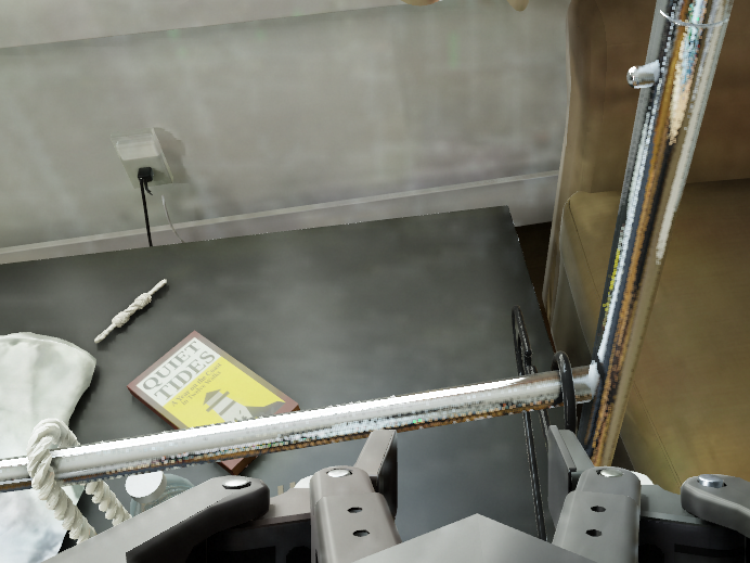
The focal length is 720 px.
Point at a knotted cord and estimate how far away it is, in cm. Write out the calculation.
Location: (143, 299)
Edge pixels: (95, 341), (166, 280)
Apparent span = √((166 - 95)² + (341 - 280)²) = 94 px
Real span ≈ 12.1 cm
Depth = focal length · real span / apparent span = 720 · 12.1 / 94 = 92.7 cm
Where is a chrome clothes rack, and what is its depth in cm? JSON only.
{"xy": [685, 22], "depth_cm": 23.4}
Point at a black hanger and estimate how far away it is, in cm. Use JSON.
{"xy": [567, 384], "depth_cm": 39.6}
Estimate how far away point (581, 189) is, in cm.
115.0
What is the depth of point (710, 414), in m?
0.85
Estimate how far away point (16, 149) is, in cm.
133.6
